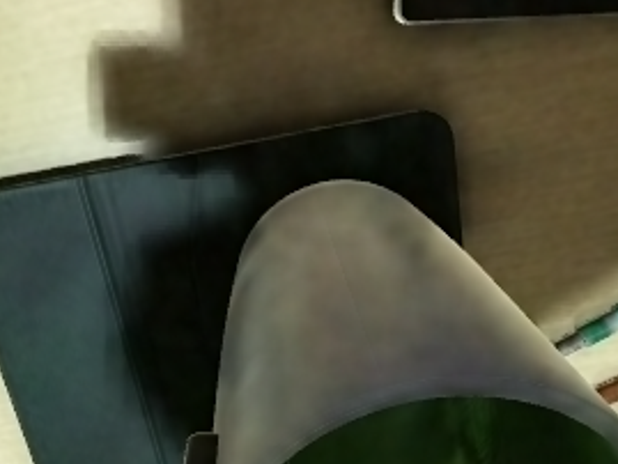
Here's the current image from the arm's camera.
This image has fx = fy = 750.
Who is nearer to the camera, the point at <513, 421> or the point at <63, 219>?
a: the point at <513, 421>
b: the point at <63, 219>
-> a
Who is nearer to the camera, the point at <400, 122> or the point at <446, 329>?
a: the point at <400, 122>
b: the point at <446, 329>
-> b
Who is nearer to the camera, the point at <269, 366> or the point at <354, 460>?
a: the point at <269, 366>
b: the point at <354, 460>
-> a
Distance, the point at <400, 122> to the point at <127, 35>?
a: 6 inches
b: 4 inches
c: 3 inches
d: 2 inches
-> b
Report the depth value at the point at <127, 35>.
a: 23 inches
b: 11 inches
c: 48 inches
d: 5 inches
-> b
